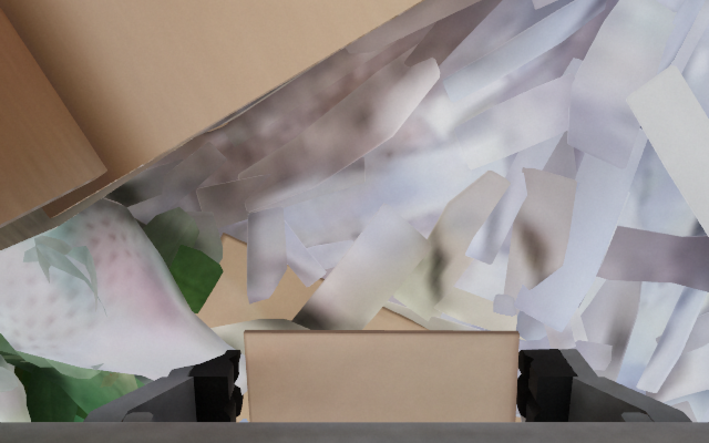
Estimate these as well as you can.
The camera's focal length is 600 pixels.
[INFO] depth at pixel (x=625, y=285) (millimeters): 205
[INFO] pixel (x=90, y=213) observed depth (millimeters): 130
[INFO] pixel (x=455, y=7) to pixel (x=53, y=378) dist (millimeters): 170
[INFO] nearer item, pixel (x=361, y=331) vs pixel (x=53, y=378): pixel (x=361, y=331)
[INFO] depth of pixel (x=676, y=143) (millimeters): 165
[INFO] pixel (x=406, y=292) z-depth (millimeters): 200
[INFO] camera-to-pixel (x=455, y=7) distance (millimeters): 159
